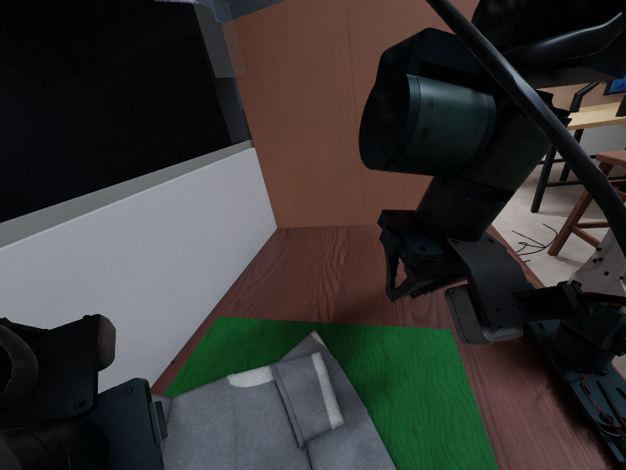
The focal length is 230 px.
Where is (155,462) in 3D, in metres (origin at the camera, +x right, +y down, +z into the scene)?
(-0.100, 0.144, 0.148)

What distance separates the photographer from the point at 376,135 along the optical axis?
0.147m

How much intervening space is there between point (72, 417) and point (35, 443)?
6.3 centimetres

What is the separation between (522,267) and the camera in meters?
0.600

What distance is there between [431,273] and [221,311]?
0.607 metres

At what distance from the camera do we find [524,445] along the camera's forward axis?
0.317 meters

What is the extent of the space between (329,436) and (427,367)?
158 mm

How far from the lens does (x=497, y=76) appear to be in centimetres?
8.6

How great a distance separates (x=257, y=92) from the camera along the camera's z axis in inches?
31.79

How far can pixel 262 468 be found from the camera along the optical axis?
25.7cm

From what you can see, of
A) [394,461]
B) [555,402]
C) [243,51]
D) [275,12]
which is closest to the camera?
[394,461]

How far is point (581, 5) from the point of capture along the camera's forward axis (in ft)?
0.365

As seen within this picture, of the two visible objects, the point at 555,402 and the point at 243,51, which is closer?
the point at 555,402

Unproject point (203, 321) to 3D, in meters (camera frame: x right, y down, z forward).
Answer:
(-0.297, 0.235, 0.630)

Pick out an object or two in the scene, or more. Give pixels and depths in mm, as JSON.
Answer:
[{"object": "board", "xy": [430, 397], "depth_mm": 292}]

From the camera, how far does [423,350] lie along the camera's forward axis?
1.135 feet

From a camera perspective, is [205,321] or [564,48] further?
[205,321]

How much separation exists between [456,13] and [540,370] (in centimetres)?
54.1
